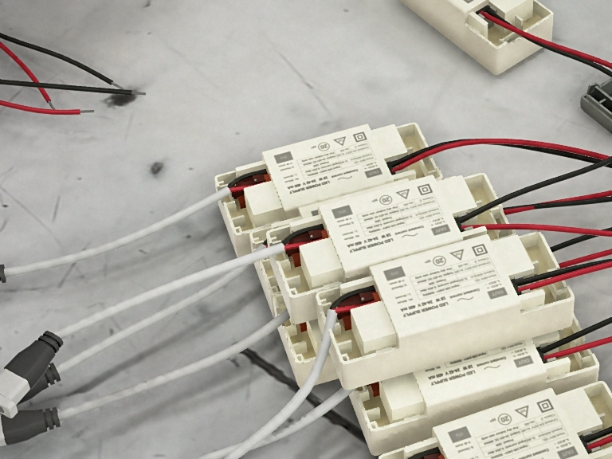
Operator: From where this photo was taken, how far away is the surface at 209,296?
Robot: 29.7 inches
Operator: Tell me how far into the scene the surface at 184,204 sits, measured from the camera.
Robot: 31.2 inches
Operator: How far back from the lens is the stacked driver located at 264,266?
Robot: 29.3 inches
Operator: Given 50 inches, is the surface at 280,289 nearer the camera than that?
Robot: yes
